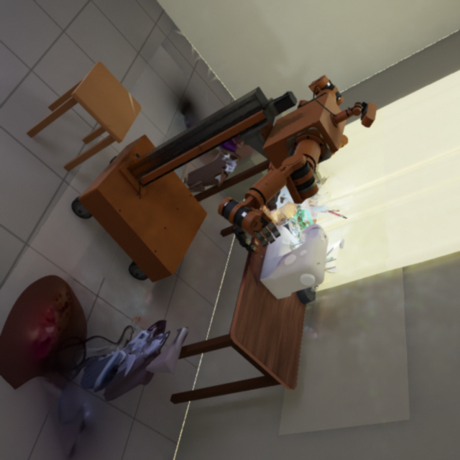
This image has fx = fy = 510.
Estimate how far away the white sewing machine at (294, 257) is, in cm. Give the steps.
Real span ≈ 34.2 cm
Opposite edges: (262, 268), (327, 246)
Apparent span = √((327 - 262)² + (268 - 246)²) = 69 px
Depth = focal length · real span / apparent span = 510 · 34.2 / 69 = 252.8 cm
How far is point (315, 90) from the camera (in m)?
2.540
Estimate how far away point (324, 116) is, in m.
2.141
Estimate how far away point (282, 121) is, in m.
2.386
